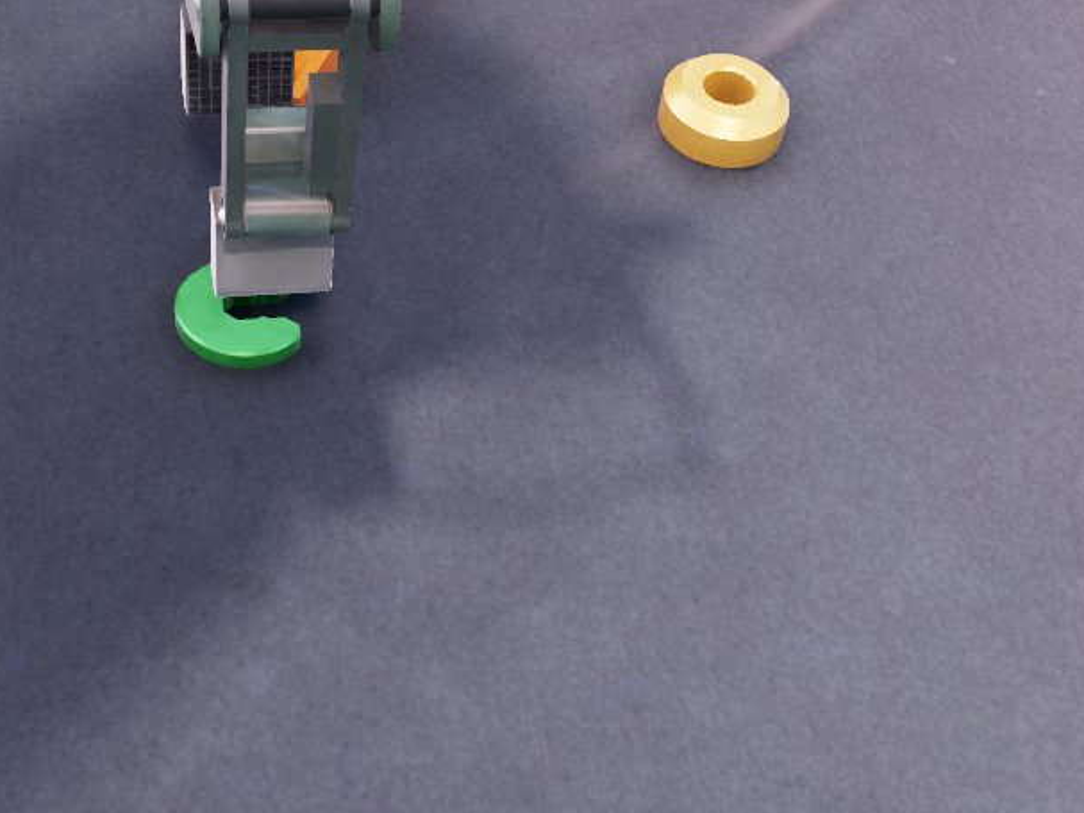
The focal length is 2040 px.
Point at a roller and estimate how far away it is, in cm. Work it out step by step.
Location: (715, 127)
Endpoints: (662, 95), (785, 126)
Size in pixels = sqrt((785 - 662)^2 + (126 - 95)^2) = 127 px
Actual size ≈ 2.5 cm
Distance = focal length * actual size / size in pixels = 2040 * 2.5 / 127 = 40.2 cm
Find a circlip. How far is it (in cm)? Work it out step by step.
Location: (209, 335)
Endpoints: (175, 300), (299, 344)
Size in pixels = sqrt((299 - 175)^2 + (344 - 300)^2) = 132 px
Actual size ≈ 2.3 cm
Distance = focal length * actual size / size in pixels = 2040 * 2.3 / 132 = 35.5 cm
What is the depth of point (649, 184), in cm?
39.7
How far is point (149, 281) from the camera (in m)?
0.365
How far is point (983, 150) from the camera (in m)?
0.421
